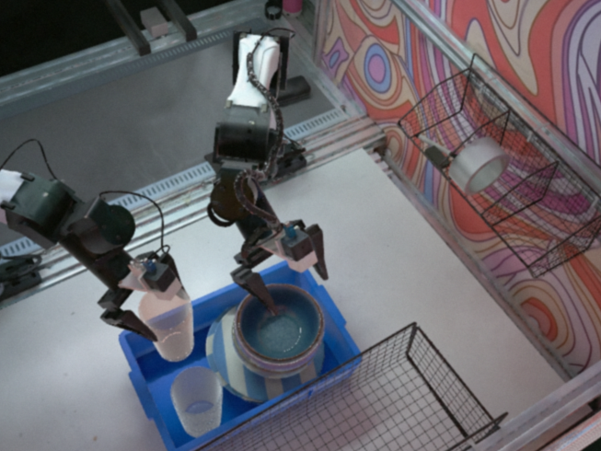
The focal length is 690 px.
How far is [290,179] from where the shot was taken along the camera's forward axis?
151.8 centimetres

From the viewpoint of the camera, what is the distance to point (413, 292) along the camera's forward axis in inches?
54.16

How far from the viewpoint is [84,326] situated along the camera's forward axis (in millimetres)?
1289

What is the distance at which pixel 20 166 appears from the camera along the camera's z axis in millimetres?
1499

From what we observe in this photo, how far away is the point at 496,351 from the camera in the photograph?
1.313 meters

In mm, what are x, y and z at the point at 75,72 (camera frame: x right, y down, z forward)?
(-543, -370, 1668)

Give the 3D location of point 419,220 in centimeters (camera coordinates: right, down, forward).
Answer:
(25.6, -1.1, 147.7)

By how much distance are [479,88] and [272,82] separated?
0.365 m

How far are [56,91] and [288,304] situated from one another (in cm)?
82.9

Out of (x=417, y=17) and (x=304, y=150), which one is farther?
(x=304, y=150)

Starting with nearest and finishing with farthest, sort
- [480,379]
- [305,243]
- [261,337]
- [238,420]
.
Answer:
1. [305,243]
2. [238,420]
3. [261,337]
4. [480,379]

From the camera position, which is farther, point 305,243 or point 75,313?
point 75,313

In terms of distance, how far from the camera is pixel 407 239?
1.447 m

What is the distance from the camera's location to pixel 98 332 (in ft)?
4.212

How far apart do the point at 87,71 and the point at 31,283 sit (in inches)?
23.85

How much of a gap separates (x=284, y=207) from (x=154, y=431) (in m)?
0.537

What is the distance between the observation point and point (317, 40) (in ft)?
5.463
